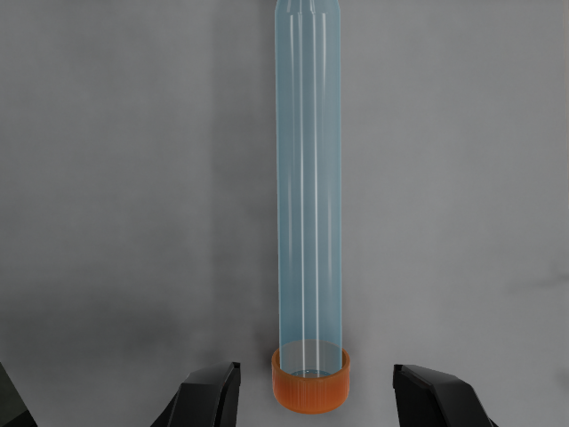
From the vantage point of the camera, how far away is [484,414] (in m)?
0.10

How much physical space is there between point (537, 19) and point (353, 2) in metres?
0.04

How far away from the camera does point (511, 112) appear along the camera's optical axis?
0.15 meters

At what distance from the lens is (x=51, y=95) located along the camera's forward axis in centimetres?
14.8

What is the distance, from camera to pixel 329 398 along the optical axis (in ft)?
0.51

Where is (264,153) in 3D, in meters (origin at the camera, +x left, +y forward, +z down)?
(0.005, 0.155, -0.015)

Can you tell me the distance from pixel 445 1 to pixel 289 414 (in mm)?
121

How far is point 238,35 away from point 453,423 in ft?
0.32

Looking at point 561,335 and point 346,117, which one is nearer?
point 346,117

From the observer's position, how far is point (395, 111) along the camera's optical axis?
0.504 feet

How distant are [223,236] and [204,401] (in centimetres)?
6.4

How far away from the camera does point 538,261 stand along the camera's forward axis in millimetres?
169

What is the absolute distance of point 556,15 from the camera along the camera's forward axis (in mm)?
147

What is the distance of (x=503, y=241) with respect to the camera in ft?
0.55

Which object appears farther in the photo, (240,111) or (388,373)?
(388,373)

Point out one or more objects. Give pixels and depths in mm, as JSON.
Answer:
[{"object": "orange capped blue tube", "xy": [297, 162], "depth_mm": 140}]

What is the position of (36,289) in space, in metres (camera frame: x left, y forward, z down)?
(0.066, 0.164, 0.020)

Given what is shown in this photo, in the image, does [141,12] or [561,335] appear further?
[561,335]
